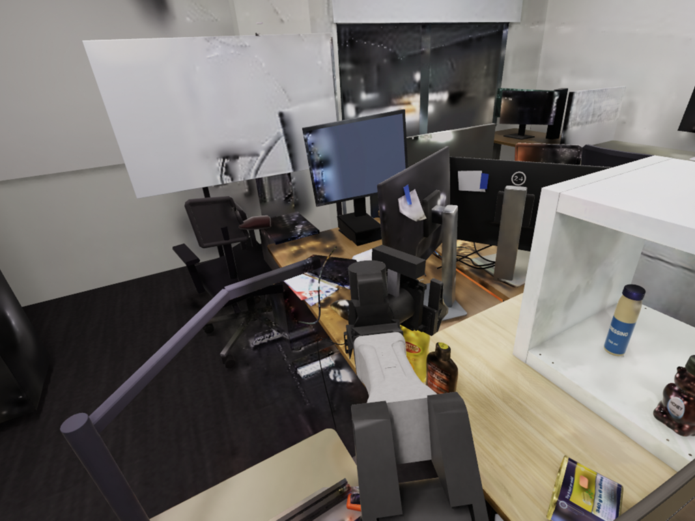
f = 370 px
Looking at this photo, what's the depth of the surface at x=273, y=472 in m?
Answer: 0.74 m
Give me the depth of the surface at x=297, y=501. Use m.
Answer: 0.69 m
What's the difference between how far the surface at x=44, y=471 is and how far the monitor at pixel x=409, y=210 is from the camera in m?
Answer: 0.66 m
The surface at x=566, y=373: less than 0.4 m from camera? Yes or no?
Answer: No
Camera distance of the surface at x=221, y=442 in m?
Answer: 1.73 m
